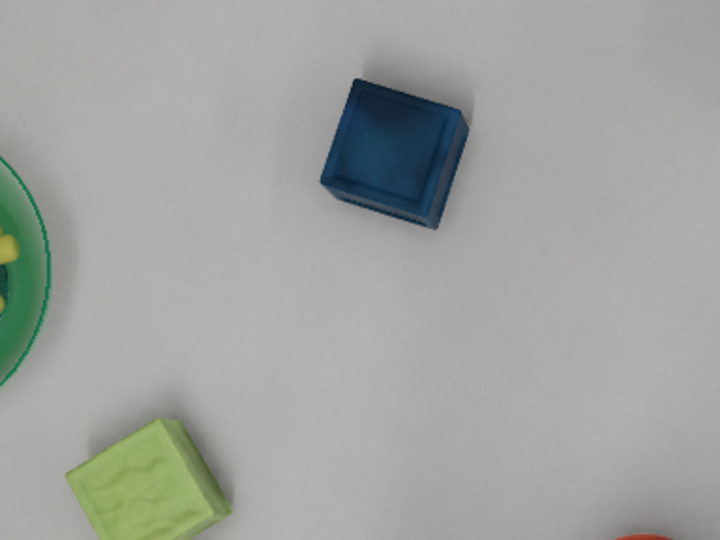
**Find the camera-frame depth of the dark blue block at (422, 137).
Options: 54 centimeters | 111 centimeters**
111 centimeters

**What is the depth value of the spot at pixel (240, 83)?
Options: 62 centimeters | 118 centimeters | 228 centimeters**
118 centimeters

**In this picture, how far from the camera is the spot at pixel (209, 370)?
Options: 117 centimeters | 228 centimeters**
117 centimeters

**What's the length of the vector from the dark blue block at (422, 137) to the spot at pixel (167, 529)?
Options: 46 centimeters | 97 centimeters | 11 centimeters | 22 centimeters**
22 centimeters

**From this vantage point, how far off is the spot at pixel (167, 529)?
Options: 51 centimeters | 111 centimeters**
111 centimeters

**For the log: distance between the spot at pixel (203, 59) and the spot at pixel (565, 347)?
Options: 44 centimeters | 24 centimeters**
24 centimeters

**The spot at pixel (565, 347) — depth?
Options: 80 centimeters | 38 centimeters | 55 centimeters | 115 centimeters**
115 centimeters

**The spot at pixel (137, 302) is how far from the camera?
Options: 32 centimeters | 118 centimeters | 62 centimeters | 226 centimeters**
118 centimeters

